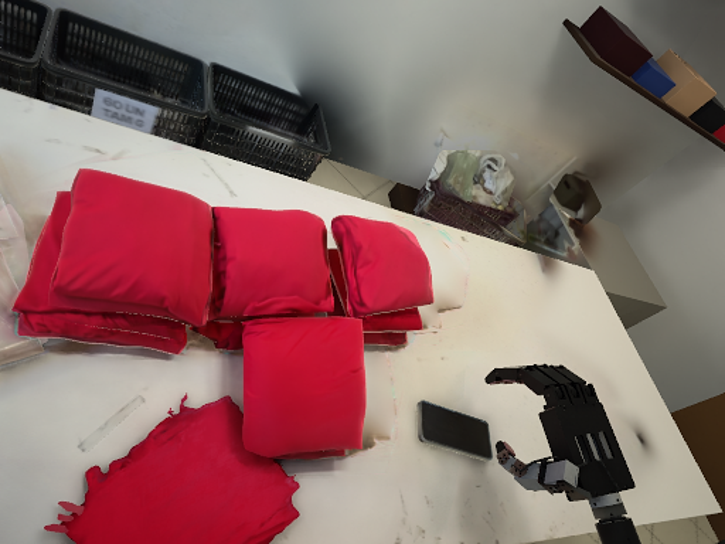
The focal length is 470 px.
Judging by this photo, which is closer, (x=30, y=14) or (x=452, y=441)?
(x=452, y=441)

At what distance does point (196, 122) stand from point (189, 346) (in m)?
1.395

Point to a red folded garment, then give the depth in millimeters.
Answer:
(299,354), 700 millimeters

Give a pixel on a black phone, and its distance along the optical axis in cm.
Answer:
(466, 434), 92.8 cm

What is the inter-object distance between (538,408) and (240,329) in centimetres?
73.1

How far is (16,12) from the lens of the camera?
5.838 feet

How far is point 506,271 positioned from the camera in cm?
137.9

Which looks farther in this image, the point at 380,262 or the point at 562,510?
the point at 562,510

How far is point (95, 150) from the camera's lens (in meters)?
0.859

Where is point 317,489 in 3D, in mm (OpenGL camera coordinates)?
(-68, -331, -724)

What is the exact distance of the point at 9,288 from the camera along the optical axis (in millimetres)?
619

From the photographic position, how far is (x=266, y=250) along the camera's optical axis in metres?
0.738

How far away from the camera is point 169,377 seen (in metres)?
0.701

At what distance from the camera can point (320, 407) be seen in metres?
0.675

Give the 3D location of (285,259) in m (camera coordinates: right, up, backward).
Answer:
(-0.121, 0.019, -0.747)

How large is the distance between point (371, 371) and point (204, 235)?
40.6 cm

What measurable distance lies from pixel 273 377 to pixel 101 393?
23.0cm

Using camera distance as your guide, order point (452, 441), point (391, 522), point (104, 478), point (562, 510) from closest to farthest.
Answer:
point (104, 478), point (391, 522), point (452, 441), point (562, 510)

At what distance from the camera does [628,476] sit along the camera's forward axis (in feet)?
2.363
